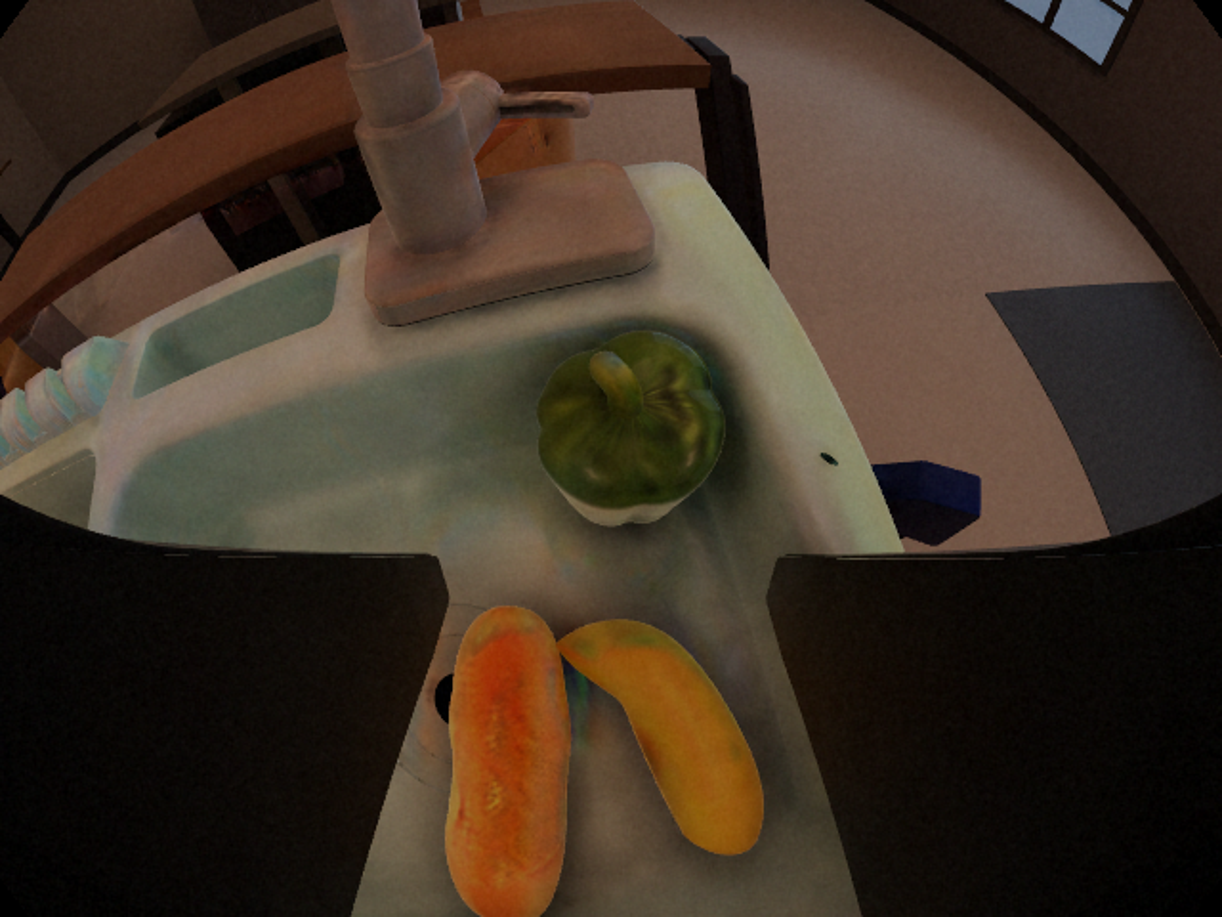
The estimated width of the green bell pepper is 45 millimetres.
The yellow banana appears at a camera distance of 112 millimetres.
